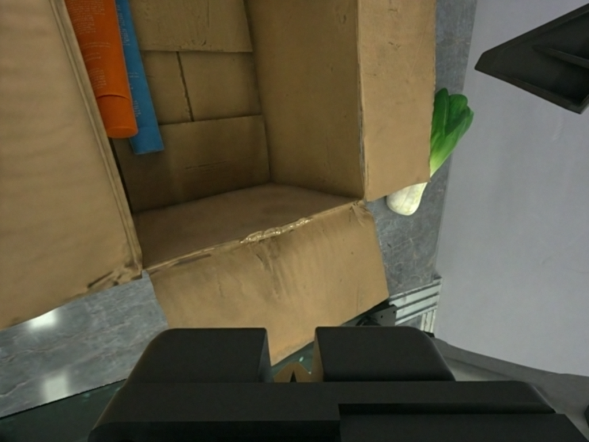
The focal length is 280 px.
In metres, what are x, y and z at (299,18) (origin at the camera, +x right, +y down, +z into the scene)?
(0.005, -0.185, 0.251)

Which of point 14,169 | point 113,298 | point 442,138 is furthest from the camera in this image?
point 442,138

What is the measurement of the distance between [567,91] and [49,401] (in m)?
0.548

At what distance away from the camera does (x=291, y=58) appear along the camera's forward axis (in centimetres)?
27.9

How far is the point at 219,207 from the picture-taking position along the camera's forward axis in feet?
0.918

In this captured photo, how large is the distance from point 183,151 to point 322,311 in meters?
0.232

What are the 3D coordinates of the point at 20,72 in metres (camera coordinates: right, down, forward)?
(-0.114, -0.062, 0.115)

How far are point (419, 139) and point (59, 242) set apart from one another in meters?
0.282

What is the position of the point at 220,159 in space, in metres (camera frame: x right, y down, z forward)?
(-0.091, -0.075, 0.338)

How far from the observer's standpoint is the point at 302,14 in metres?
0.246

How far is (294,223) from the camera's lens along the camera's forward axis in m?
0.207

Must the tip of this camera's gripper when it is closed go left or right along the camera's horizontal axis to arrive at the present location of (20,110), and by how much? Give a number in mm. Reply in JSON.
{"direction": "left", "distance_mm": 116}

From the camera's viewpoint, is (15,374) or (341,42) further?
(15,374)

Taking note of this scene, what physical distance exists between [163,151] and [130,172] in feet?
0.130

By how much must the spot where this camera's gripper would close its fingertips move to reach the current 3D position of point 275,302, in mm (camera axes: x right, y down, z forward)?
(-13, -22, 47)

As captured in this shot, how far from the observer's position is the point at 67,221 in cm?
13.0

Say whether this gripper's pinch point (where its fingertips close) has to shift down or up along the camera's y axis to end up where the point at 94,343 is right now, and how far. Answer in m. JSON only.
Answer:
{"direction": "down", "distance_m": 0.060}

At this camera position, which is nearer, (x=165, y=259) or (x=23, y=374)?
(x=165, y=259)

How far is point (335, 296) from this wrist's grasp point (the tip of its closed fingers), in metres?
0.082

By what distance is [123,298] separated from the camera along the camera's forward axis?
0.321 m

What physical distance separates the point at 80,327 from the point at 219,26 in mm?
367

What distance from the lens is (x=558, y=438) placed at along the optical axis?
0.032 meters

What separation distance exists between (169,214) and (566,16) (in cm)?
34.0

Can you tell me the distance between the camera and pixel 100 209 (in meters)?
0.139

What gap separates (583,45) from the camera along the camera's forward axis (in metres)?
0.173

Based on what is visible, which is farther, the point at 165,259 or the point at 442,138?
the point at 442,138

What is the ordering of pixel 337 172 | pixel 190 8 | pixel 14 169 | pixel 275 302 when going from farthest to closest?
pixel 190 8 > pixel 337 172 > pixel 275 302 > pixel 14 169
